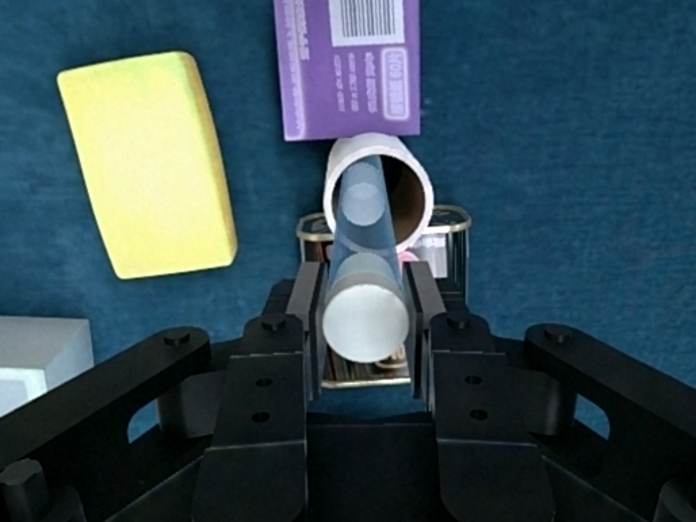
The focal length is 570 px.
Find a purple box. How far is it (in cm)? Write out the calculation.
Pixel: (352, 70)
Opposite edges: (279, 61), (419, 53)
Size in pixels = sqrt((419 - 279)^2 + (61 - 53)^2) = 140 px
True size ≈ 6.6 cm
Distance = focal length * true size / size in pixels = 570 * 6.6 / 140 = 26.9 cm
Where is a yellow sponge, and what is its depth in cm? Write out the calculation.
Pixel: (136, 172)
Opposite edges: (123, 59), (182, 271)
Size in pixels = sqrt((182 - 123)^2 + (271 - 59)^2) = 220 px
True size ≈ 10.8 cm
Distance = focal length * true size / size in pixels = 570 * 10.8 / 220 = 28.0 cm
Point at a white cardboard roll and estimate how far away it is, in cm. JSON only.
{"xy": [419, 194], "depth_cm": 26.1}
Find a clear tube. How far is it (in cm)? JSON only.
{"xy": [352, 234], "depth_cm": 16.8}
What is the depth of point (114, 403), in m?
0.091
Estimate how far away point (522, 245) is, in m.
0.350
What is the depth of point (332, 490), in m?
0.073
